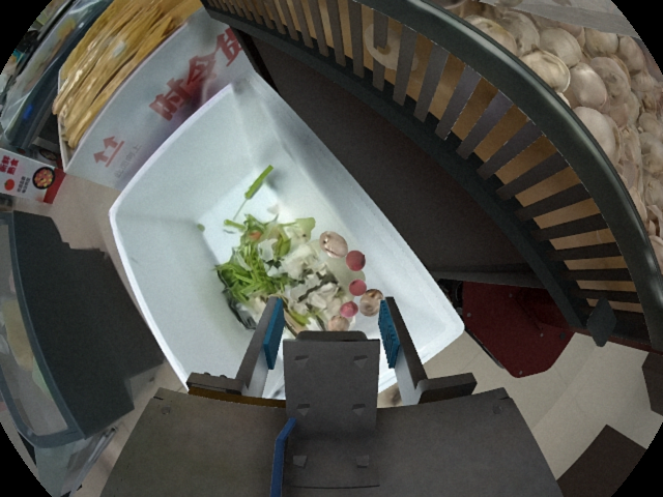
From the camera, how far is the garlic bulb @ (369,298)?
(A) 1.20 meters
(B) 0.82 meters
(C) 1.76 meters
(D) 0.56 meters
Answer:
(D) 0.56 meters
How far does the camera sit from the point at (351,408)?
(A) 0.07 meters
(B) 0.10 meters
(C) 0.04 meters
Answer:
(A) 0.07 meters
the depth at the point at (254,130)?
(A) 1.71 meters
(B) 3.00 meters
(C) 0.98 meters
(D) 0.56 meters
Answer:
(D) 0.56 meters
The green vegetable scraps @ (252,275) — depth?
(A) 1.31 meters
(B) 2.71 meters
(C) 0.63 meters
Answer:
(C) 0.63 meters
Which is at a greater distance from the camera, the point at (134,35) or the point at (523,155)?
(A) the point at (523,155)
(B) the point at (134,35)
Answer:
(B) the point at (134,35)
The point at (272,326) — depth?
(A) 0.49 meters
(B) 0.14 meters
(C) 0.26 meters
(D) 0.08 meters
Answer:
(B) 0.14 meters
